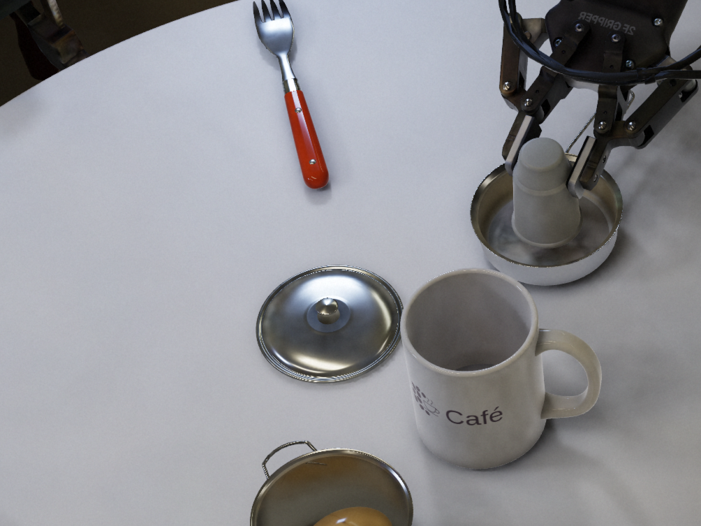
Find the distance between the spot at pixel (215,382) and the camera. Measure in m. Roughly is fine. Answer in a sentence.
From the lens, the spot at pixel (215,382) is about 1.6 m away.
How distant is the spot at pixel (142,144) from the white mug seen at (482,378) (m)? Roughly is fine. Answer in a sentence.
The direct distance between the white mug seen at (482,378) and the spot at pixel (142,144) works out to 0.4 m.
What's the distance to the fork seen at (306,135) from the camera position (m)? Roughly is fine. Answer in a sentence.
The fork seen at (306,135) sits 1.7 m from the camera.
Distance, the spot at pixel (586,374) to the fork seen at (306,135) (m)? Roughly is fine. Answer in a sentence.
A straight line from the spot at pixel (586,374) to the fork seen at (306,135) would be 0.3 m long.
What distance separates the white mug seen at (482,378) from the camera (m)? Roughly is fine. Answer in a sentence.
The camera sees the white mug seen at (482,378) at a depth of 1.5 m.
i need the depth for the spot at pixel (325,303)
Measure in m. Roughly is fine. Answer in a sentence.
In this image, the depth of the spot at pixel (325,303) is roughly 1.6 m.
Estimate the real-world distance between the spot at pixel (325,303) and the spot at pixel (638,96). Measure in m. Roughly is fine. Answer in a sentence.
A string stretched from the spot at pixel (325,303) to the spot at pixel (638,96) would measure 0.3 m.
